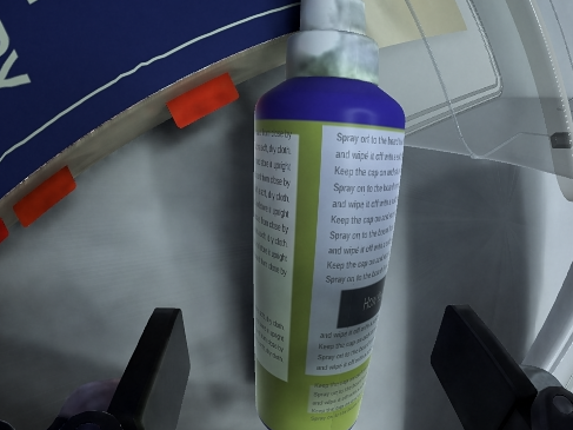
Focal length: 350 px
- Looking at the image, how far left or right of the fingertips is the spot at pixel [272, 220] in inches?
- 0.5 inches left
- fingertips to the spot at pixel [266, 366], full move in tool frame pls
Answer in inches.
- 0.6 inches left / 1.4 inches down / 0.8 inches forward
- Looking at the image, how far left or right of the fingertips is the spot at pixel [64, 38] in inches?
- 3.0 inches left
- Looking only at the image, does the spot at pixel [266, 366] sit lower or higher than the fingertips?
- lower
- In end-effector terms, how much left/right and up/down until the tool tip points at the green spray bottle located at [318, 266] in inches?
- 0.1 inches right / 0.5 inches up
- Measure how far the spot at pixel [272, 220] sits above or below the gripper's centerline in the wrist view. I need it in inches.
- 0.9 inches up
